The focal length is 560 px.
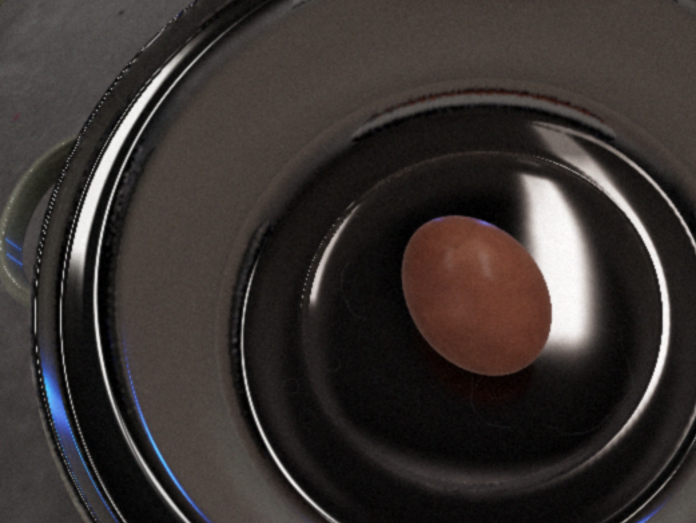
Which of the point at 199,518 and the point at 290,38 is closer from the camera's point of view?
the point at 199,518

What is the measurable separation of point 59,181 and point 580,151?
195 mm

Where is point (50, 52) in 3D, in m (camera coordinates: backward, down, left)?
(-0.431, -0.185, 0.269)

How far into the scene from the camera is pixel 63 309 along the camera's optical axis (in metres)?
0.134

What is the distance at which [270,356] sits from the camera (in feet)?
0.673

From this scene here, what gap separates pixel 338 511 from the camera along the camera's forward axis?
174 mm

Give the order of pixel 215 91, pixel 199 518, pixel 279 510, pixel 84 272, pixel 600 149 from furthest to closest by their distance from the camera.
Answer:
pixel 600 149
pixel 215 91
pixel 279 510
pixel 84 272
pixel 199 518

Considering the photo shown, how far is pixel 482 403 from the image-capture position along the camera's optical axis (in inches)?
7.03

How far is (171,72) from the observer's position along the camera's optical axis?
17.1 cm

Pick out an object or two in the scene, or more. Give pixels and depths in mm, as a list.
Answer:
- brown egg (482, 270): 157 mm

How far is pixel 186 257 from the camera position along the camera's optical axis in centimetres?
18.6

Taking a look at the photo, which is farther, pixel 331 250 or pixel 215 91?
pixel 331 250

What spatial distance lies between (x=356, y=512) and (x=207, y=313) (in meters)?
0.087

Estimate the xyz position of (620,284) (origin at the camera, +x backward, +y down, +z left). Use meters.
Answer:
(-0.186, 0.010, -0.098)

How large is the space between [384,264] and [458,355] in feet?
0.190

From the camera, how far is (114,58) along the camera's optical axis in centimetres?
39.9

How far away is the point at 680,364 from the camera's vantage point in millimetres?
171

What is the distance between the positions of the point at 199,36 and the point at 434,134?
0.108 m
